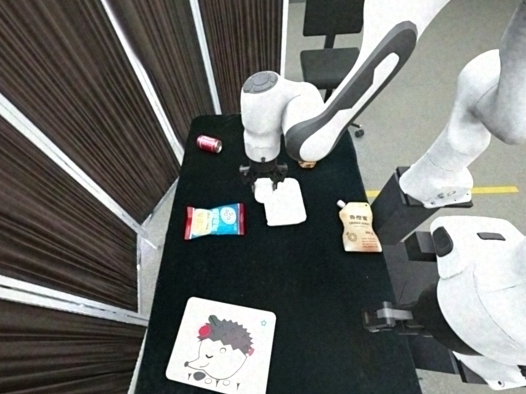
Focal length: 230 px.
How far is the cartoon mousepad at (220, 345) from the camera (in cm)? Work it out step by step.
Physical size ≈ 25.8 cm
Edge pixels: (177, 335), (269, 358)
Apparent size = √((269 − 177)² + (358 − 335)²) = 95 px
Depth = focal length × physical size ÷ apparent size = 230 × 25.8 ÷ 95 = 62.5 cm
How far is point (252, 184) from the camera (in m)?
0.70
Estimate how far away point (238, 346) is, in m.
0.61
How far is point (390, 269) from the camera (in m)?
1.25
